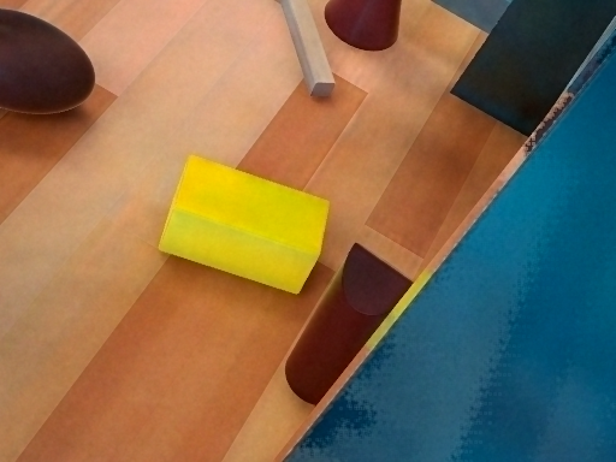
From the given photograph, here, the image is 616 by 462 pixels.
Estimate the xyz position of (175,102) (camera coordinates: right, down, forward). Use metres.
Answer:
(-0.058, -0.056, 0.532)

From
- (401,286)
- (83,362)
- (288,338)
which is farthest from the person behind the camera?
(288,338)

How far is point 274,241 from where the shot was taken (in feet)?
1.525

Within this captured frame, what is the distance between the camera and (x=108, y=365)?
443 mm

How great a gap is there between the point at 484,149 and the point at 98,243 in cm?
20.0

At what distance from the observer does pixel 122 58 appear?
1.767ft

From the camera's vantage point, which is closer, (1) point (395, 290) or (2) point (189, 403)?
(1) point (395, 290)

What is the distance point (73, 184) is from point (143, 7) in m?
0.114

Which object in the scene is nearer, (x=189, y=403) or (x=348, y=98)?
(x=189, y=403)

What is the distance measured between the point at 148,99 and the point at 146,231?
0.238 ft

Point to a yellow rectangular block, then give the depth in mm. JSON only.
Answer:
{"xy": [229, 238], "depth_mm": 467}

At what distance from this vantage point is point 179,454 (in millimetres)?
430

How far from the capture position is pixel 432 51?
23.98 inches

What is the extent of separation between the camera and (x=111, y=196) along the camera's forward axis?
49.0 cm

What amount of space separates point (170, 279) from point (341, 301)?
0.288 feet

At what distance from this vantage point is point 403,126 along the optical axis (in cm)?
56.9

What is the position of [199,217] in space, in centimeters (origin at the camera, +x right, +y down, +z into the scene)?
(-4.1, -0.5, 46.1)

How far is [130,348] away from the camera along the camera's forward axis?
0.450m

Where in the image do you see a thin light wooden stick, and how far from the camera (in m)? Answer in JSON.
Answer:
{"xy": [315, 60], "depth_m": 0.562}
